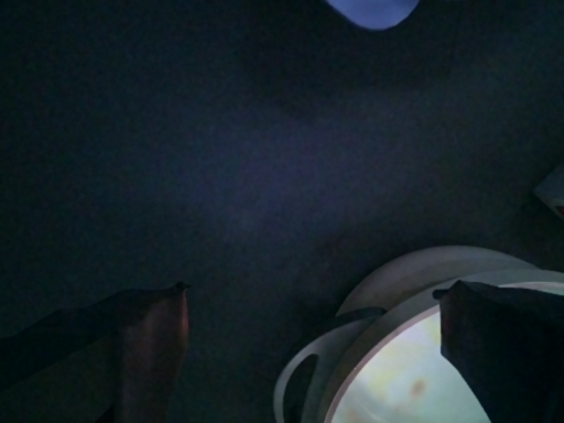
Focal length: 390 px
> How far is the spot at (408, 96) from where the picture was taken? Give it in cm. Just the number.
15.3
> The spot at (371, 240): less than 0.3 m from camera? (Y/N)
Y.
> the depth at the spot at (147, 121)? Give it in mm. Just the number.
155
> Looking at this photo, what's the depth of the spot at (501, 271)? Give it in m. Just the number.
0.113
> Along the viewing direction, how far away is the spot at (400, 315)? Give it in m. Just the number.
0.112
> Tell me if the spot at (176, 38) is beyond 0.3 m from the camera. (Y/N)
N.
